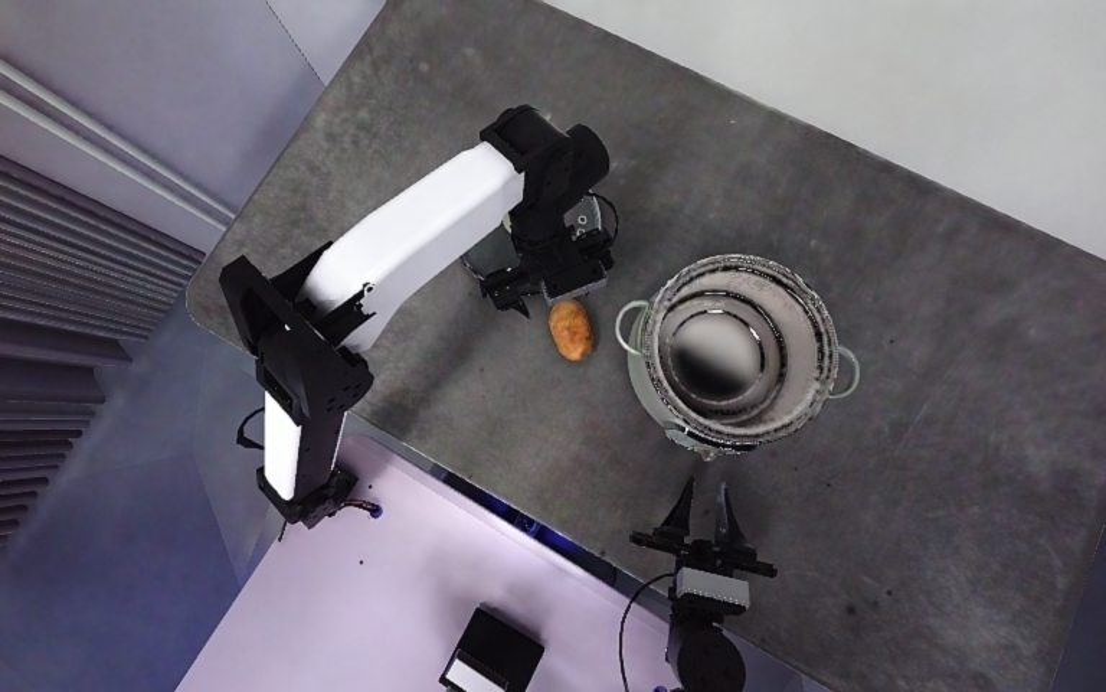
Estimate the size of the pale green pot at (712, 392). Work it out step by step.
True size ≈ 25.9 cm
Edge pixels: (645, 409), (820, 299)
Size in pixels = √((820 - 645)² + (409 - 299)²) = 207 px
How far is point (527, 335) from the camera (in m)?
0.694
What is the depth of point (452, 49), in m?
0.780
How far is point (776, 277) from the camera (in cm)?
57.3
